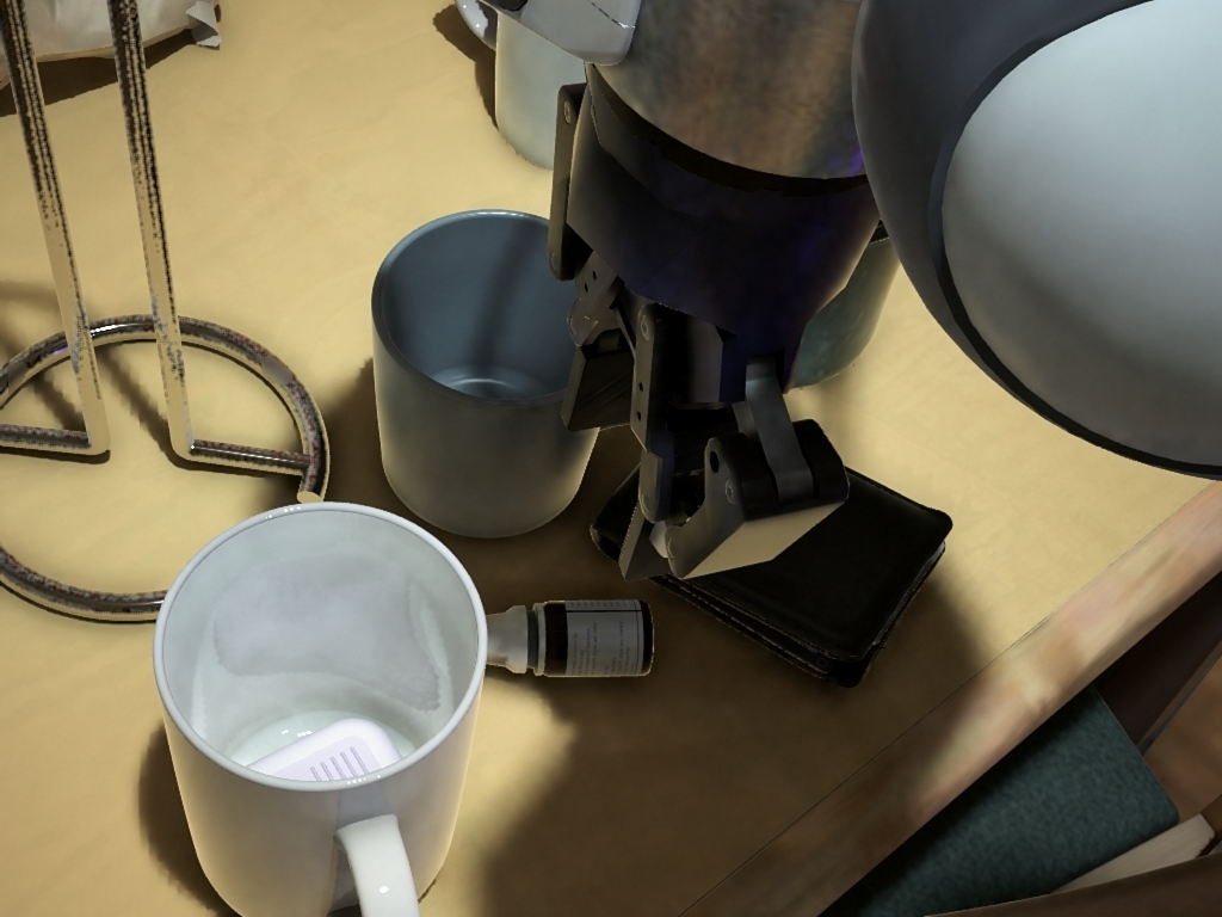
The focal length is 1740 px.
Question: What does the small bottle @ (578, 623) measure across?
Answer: 2.6 cm

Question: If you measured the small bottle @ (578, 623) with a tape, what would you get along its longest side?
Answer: 3.7 cm

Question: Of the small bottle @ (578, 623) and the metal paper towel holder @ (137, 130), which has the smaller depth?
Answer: The metal paper towel holder

